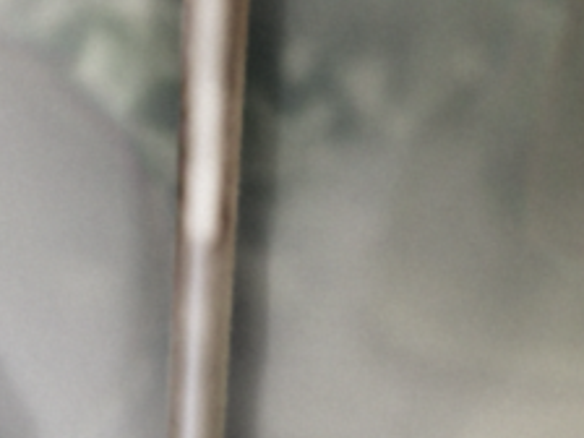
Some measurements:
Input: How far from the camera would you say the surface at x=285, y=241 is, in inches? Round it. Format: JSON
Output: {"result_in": 7}
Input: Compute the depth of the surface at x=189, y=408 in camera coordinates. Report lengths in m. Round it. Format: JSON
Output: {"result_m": 0.16}
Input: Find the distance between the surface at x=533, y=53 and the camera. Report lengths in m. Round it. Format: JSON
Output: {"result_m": 0.16}
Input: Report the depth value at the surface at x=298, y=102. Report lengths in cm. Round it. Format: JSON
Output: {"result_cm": 16}
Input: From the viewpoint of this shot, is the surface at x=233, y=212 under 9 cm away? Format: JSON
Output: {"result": false}
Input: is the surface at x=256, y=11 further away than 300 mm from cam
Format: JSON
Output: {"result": false}
